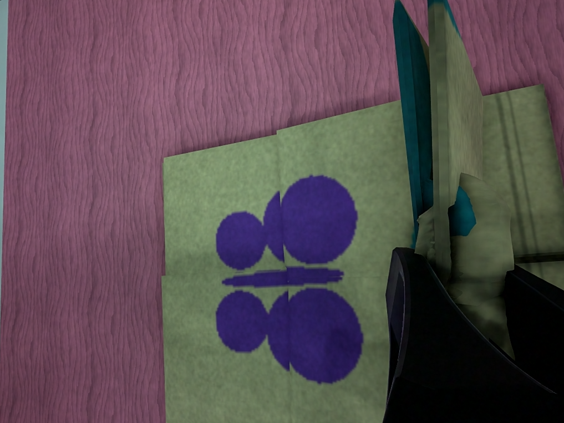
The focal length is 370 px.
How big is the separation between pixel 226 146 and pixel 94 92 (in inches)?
5.62

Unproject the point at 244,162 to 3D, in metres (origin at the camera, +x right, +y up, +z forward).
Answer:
(-0.021, 0.028, 0.209)

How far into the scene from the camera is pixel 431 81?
10.2cm

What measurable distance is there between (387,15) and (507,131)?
3.67 inches

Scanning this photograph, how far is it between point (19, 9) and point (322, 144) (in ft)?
1.086

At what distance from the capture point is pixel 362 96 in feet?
0.681

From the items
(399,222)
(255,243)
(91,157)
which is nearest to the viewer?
(399,222)

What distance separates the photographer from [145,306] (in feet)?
0.806

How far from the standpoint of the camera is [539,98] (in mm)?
168

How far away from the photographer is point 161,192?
0.825 ft

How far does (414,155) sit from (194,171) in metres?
0.146

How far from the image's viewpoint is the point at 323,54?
0.720 ft

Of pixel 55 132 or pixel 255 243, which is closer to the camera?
pixel 255 243

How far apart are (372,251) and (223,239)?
8.5 cm

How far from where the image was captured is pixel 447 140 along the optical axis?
10.0cm

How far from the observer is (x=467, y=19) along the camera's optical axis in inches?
7.55

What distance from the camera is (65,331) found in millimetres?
269

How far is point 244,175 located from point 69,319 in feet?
0.580

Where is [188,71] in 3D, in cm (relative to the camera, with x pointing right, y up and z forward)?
(-6.4, 9.6, 25.5)

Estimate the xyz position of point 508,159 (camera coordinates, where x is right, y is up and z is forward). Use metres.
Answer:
(0.104, 0.024, 0.170)

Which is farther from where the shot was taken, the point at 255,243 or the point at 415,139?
the point at 255,243

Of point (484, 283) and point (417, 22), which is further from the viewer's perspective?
point (417, 22)

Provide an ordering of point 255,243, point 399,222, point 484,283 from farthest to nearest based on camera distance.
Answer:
point 255,243 → point 399,222 → point 484,283
